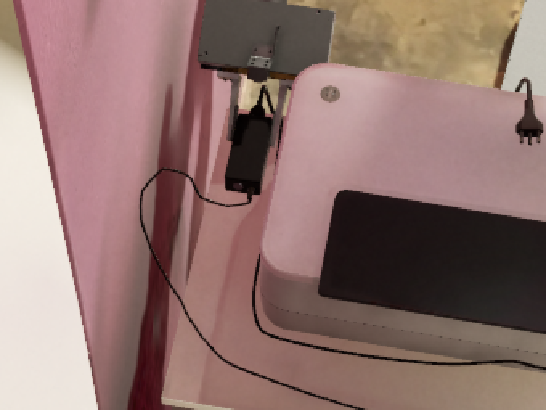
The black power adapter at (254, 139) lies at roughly 1.8 m from the camera.
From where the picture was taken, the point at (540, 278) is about 1.6 m away.
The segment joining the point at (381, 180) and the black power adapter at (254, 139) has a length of 0.2 m.
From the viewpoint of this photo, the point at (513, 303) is 1.6 m away.
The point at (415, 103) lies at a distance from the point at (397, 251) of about 0.2 m.
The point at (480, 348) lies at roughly 1.7 m from the camera.
